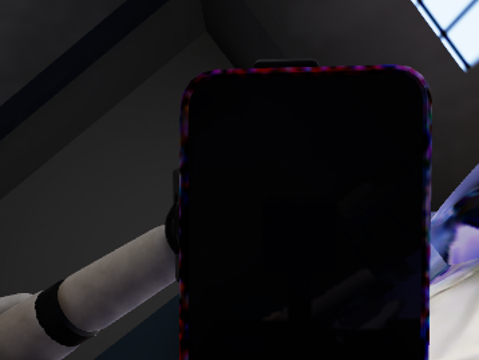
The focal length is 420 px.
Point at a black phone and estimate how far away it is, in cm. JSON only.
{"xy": [258, 285], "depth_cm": 11.9}
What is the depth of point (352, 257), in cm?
11.9
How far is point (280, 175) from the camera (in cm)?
11.9
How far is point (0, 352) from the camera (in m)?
0.38
